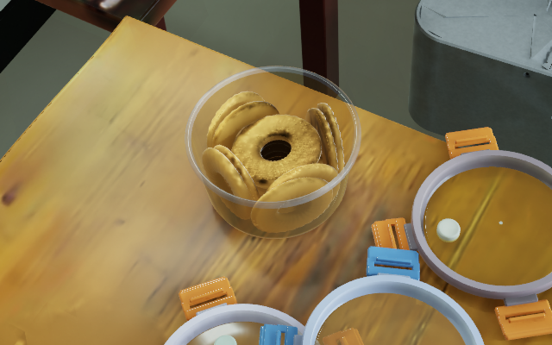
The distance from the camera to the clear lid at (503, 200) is 30.4 inches.
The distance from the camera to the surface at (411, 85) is 59.0 inches.
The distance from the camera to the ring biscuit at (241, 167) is 29.0 inches.
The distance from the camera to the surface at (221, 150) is 29.4 inches.
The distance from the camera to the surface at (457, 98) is 57.0 inches.
